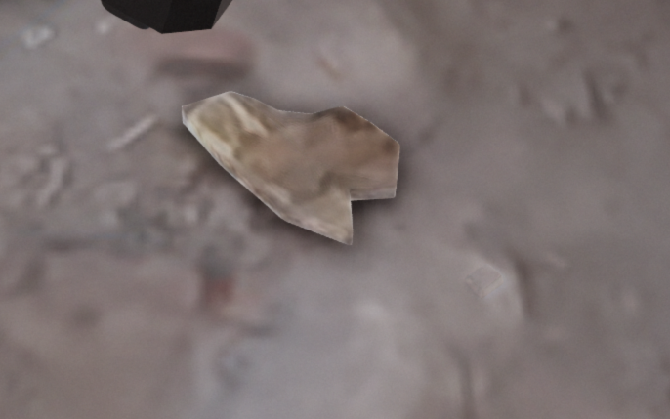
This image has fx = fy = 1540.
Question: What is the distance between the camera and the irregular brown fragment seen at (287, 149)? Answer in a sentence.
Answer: The picture puts the irregular brown fragment seen at (287, 149) at a depth of 15.9 inches.

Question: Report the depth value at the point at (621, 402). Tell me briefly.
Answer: The depth of the point at (621, 402) is 14.7 inches.

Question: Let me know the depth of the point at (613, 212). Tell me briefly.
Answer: The depth at the point at (613, 212) is 16.0 inches.

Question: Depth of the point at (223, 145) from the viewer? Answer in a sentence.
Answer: From where the picture was taken, the point at (223, 145) is about 15.9 inches away.

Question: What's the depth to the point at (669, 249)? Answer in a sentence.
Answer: The range from the camera to the point at (669, 249) is 15.7 inches.

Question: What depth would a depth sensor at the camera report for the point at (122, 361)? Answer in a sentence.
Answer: Seen from the camera, the point at (122, 361) lies at a depth of 14.7 inches.

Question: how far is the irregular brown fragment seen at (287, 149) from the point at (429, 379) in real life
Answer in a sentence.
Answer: The segment joining the point at (429, 379) and the irregular brown fragment seen at (287, 149) has a length of 2.9 inches.

